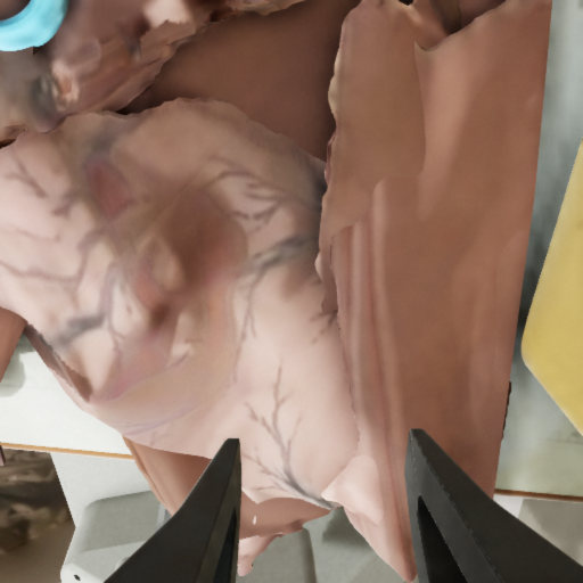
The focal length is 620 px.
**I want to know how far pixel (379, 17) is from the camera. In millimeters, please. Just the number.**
193

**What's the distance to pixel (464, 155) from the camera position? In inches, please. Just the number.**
8.4

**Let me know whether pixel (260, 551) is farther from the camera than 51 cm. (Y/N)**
N

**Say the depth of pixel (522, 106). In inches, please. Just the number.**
8.4

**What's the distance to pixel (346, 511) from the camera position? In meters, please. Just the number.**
0.265

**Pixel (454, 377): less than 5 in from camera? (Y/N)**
N

